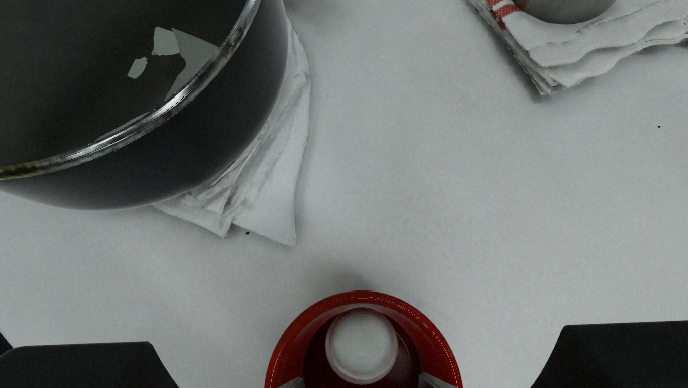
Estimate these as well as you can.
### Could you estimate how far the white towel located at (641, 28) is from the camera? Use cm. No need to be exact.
It's roughly 29 cm from the lens.

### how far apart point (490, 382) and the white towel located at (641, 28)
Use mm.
Looks like 281 mm.

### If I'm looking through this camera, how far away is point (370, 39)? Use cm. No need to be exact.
Maybe 33 cm.

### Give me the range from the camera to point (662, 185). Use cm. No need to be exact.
It's about 28 cm away.

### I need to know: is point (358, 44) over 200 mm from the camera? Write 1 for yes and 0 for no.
1

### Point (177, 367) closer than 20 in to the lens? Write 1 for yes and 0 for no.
1

